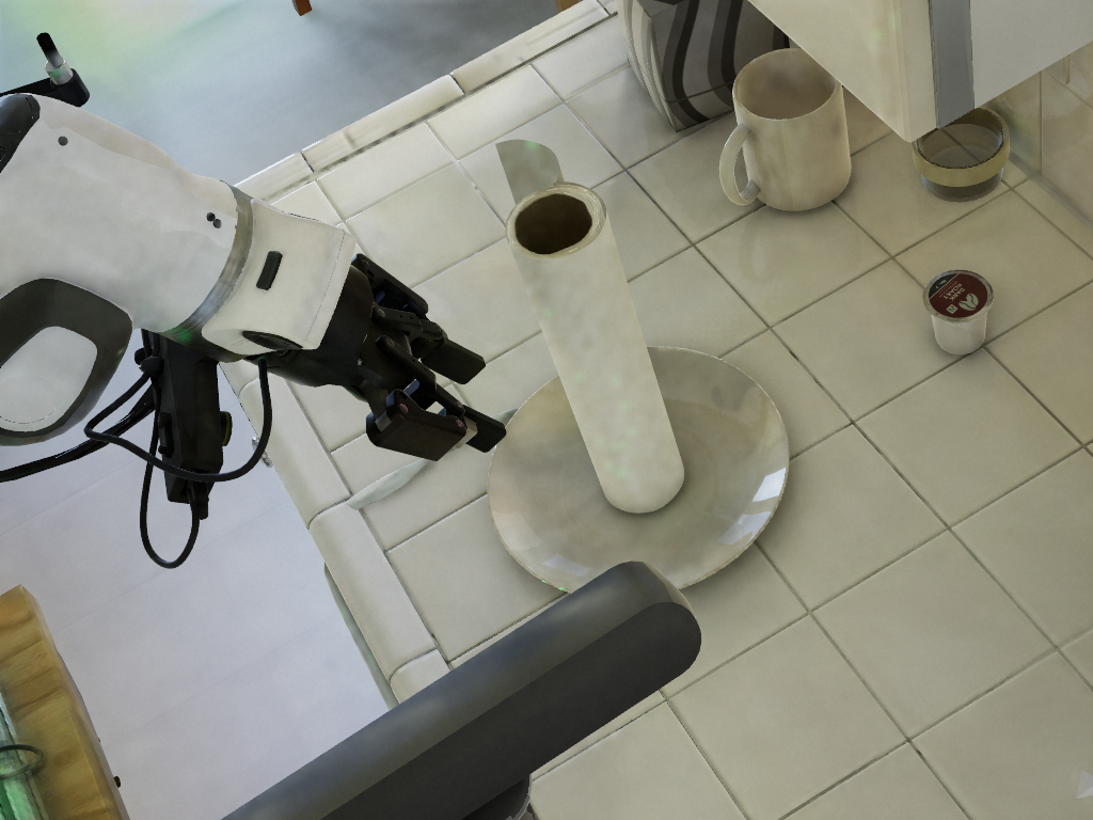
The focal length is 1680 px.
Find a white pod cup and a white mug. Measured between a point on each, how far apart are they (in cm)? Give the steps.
White pod cup: pixel (961, 312), depth ≈ 118.1 cm
White mug: pixel (794, 160), depth ≈ 129.0 cm
Offset across the image ≈ 15.9 cm
Depth offset = 129.0 - 118.1 = 10.9 cm
Total distance = √(offset across the image² + depth offset²) = √(15.9² + 10.9²) = 19.3 cm
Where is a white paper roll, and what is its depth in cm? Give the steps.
Position in the image: (633, 428)
Edge pixels: (544, 336), (634, 309)
Span in pixels = √((634 - 544)² + (336 - 309)²) = 94 px
True span ≈ 5.9 cm
Distance from the camera = focal length · true span / span in pixels = 1680 · 5.9 / 94 = 105.4 cm
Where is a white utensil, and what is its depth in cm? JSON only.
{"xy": [398, 482], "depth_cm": 126.2}
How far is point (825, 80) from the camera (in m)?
1.308
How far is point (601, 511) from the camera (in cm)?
119.9
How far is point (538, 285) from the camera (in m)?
1.002
